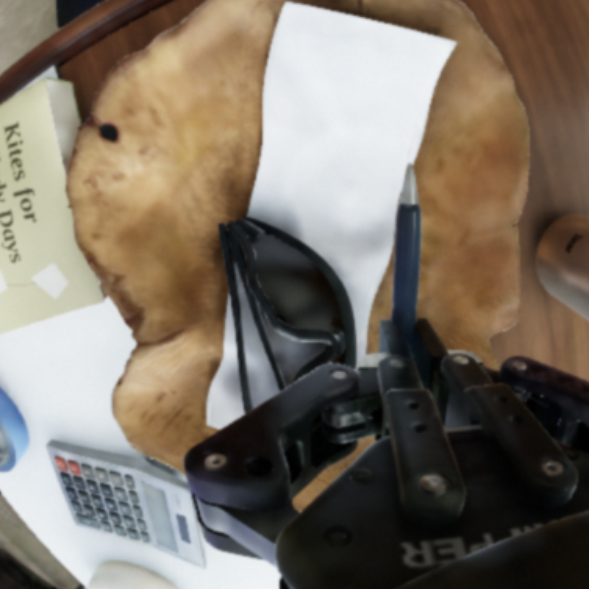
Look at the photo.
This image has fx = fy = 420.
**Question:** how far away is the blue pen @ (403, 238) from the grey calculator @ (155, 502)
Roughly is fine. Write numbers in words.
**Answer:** Eleven inches.

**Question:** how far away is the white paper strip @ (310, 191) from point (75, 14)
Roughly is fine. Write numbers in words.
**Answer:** Twenty-one inches.

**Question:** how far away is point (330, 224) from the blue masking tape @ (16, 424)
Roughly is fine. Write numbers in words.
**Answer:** Twelve inches.

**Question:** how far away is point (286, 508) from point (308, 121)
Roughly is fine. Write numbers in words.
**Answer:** Seven inches.

